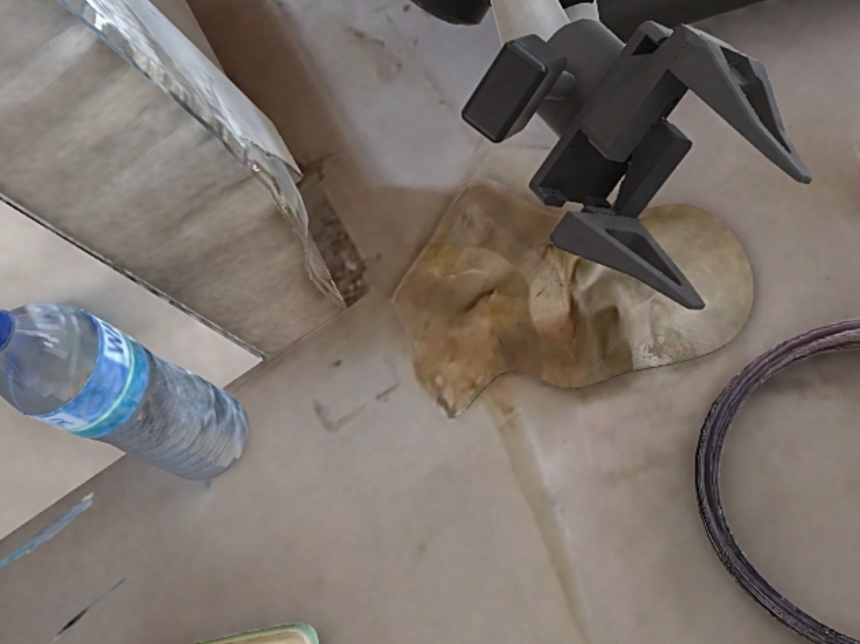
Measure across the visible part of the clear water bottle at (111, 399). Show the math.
Physical size ≈ 8.6 cm
Opposite edges: (93, 439), (139, 343)
Apparent size = √((139 − 93)² + (439 − 343)²) = 106 px
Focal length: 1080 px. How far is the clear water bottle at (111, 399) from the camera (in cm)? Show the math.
Depth = focal length × physical size ÷ apparent size = 1080 × 8.6 ÷ 106 = 87.6 cm
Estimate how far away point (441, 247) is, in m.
1.013
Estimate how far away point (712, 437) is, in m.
0.849
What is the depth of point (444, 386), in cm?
98.1
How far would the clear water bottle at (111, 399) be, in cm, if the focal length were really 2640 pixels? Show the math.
Depth = focal length × physical size ÷ apparent size = 2640 × 8.6 ÷ 106 = 214.2 cm
